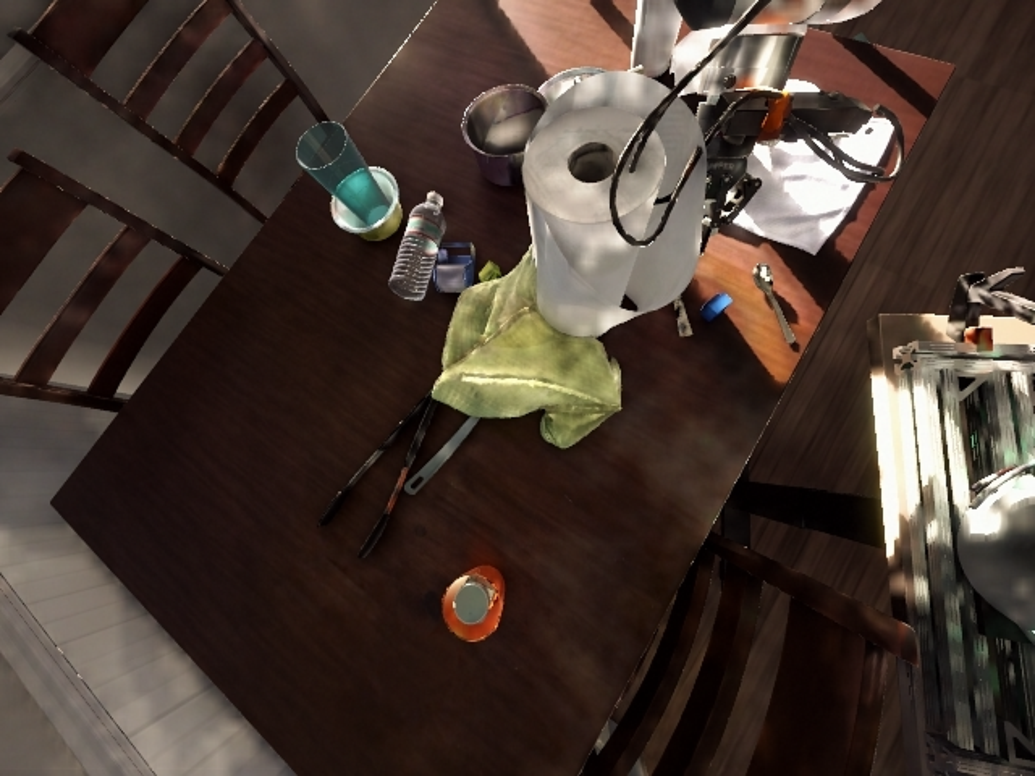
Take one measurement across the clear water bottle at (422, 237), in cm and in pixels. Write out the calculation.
Actual size ≈ 18.2 cm
Edges: (404, 297), (434, 200)
Apparent size = √((434 − 404)² + (297 − 200)²) = 102 px
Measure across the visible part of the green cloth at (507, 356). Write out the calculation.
Actual size ≈ 30.5 cm
Edges: (460, 293), (573, 444)
Apparent size = √((573 − 460)² + (444 − 293)²) = 189 px
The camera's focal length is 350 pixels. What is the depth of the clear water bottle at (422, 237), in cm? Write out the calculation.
Distance from the camera = focal length × actual size / apparent size = 350 × 18.2 / 102 = 62.5 cm
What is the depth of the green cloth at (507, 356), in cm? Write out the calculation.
Distance from the camera = focal length × actual size / apparent size = 350 × 30.5 / 189 = 56.5 cm
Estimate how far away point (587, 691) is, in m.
0.47
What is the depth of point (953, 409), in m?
0.44
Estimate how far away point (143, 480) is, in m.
0.64
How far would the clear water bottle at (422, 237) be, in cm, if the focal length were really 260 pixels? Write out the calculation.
Distance from the camera = focal length × actual size / apparent size = 260 × 18.2 / 102 = 46.4 cm
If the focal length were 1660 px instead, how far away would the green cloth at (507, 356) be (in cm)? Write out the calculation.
Distance from the camera = focal length × actual size / apparent size = 1660 × 30.5 / 189 = 267.9 cm
